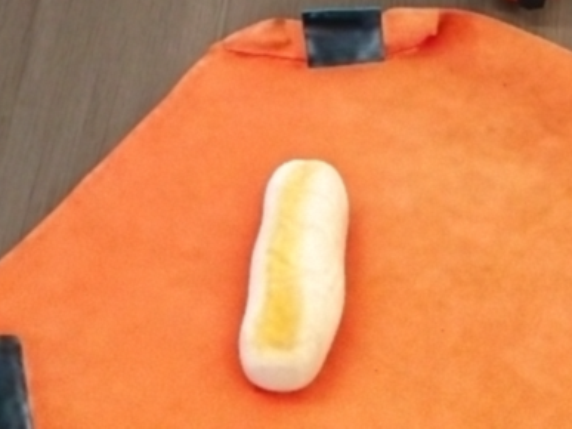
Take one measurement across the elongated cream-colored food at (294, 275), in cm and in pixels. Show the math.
True size ~ 3.4 cm
Edges: (250, 268), (344, 283)
Size in pixels = sqrt((344 - 250)**2 + (283 - 268)**2) = 95 px
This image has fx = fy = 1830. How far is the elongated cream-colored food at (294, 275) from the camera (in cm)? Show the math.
Depth = focal length * true size / size in pixels = 1830 * 3.4 / 95 = 65.5 cm
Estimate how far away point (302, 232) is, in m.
0.644
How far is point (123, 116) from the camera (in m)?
0.723
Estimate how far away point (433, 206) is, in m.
0.682
